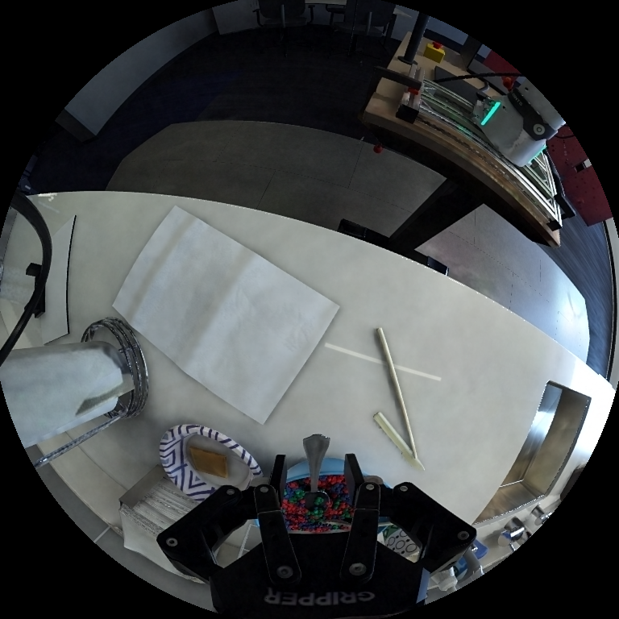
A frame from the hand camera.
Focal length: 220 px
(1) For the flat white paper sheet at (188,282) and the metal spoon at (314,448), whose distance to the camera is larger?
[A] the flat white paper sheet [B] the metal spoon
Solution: [A]
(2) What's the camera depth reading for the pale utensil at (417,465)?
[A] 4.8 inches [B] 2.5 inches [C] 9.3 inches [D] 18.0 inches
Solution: [C]
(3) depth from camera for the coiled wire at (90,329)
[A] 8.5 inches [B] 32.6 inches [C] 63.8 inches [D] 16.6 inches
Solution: [A]
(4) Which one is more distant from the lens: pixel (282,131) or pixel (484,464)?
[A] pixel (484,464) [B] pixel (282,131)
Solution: [B]
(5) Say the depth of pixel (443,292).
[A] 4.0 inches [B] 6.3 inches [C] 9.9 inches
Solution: [C]
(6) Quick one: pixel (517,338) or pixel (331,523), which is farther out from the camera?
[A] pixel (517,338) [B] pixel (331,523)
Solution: [A]
